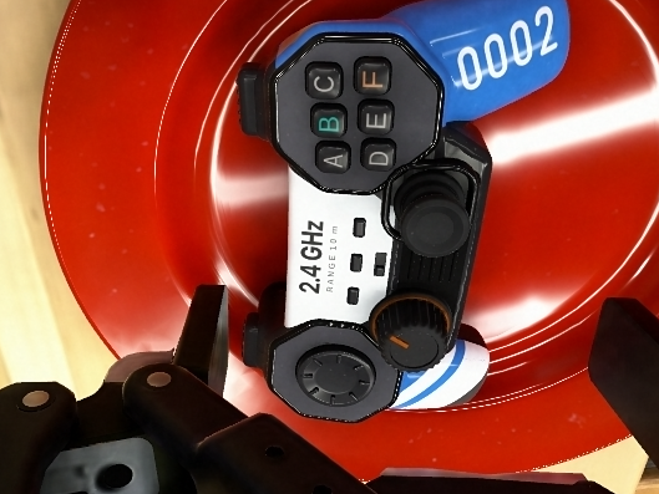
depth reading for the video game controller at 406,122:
178 millimeters
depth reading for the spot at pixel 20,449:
90 millimeters
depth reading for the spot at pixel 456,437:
281 millimeters
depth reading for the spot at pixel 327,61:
171 millimeters
